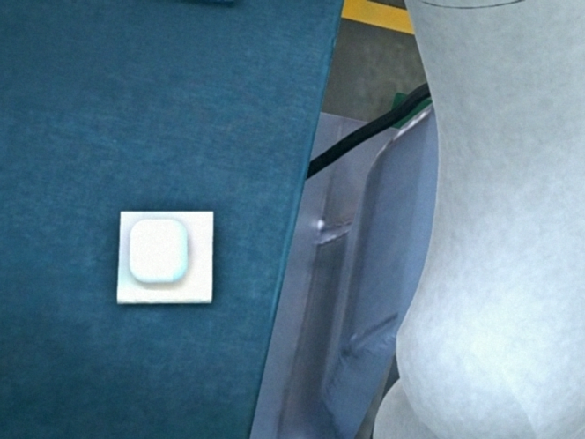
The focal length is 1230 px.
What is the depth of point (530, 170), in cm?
54.8
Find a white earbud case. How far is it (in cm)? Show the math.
Position in the image: (153, 261)
Edge pixels: (158, 219), (158, 281)
Size in the image = 281 − 219 = 62 px
Physical size ≈ 5.2 cm
Distance from the camera = focal length × physical size ÷ size in the image = 1230 × 5.2 ÷ 62 = 103.2 cm
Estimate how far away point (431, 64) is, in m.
0.55
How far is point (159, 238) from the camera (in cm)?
98.3
